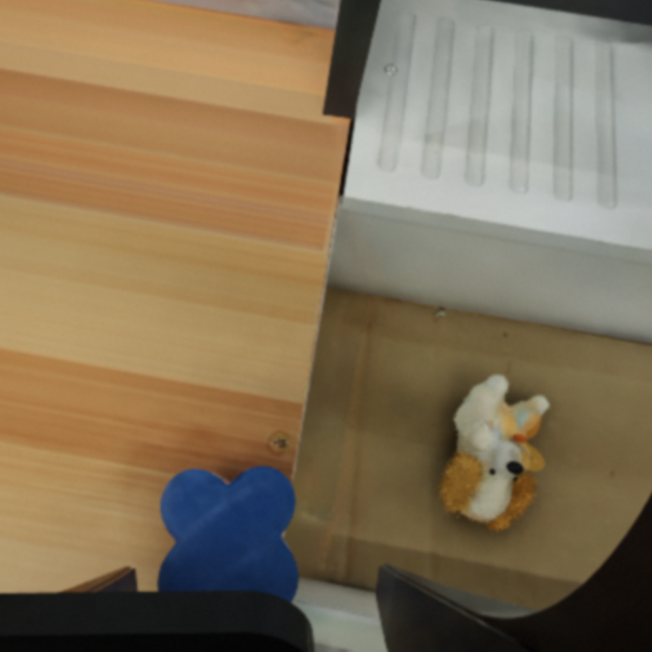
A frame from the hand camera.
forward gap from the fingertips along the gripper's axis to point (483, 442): 95 mm
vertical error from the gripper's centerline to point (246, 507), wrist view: 16 mm up
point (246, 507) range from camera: 150 mm
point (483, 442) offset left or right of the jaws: 99 mm to the right
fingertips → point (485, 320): 222 mm
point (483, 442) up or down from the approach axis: down
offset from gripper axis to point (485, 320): 129 mm to the right / 14 mm down
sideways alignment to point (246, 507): 3 mm to the left
